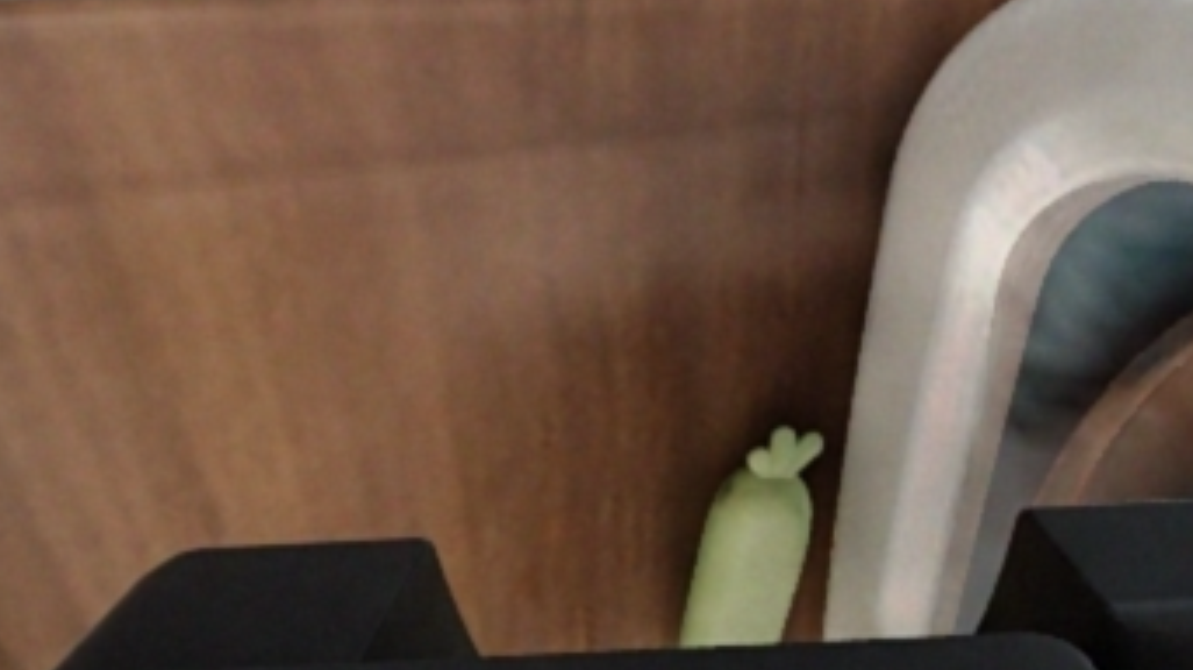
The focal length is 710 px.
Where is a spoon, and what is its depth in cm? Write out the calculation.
Pixel: (734, 553)
Edge pixels: (705, 531), (805, 553)
Size in pixels = sqrt((805 - 705)^2 + (553 - 531)^2) = 102 px
Actual size ≈ 2.0 cm
Depth = focal length * actual size / size in pixels = 710 * 2.0 / 102 = 13.9 cm
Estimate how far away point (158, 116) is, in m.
0.089
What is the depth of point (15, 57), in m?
0.082
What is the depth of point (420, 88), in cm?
9.8
